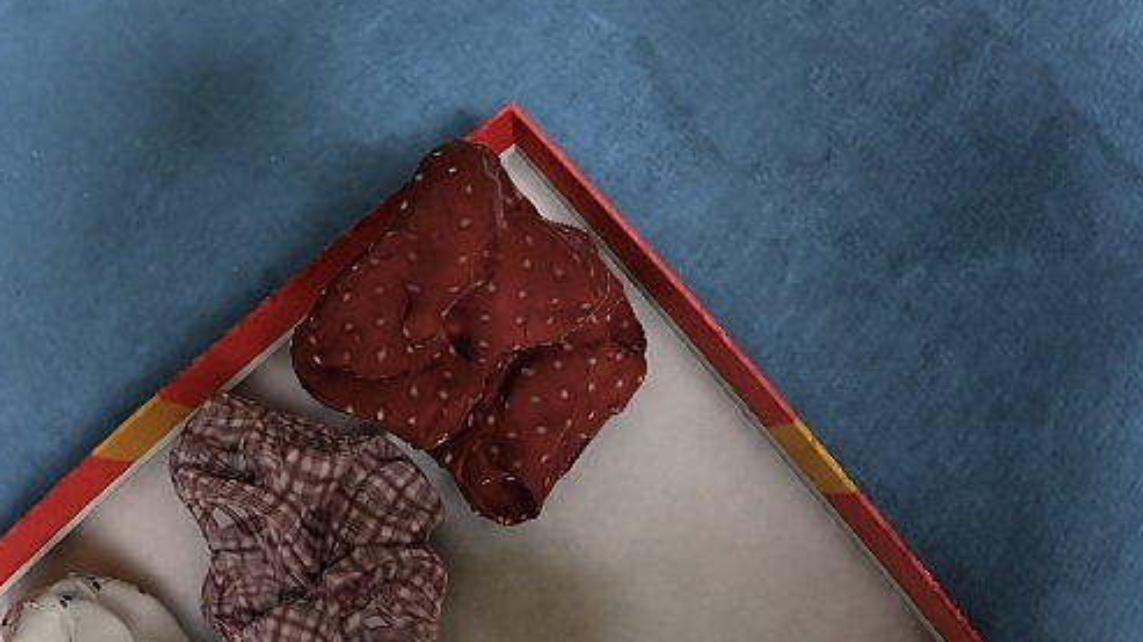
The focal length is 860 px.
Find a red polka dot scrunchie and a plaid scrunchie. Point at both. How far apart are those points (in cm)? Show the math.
Red polka dot scrunchie: pixel (504, 358), depth ≈ 23.0 cm
Plaid scrunchie: pixel (277, 585), depth ≈ 22.5 cm
Offset in the image plane ≈ 9.1 cm
Depth offset = 23.0 - 22.5 = 0.5 cm
Distance = √(offset in the image plane² + depth offset²) = √(9.1² + 0.5²) = 9.1 cm
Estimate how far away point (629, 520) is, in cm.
24.8
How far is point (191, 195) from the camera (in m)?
0.271
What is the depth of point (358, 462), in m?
0.226
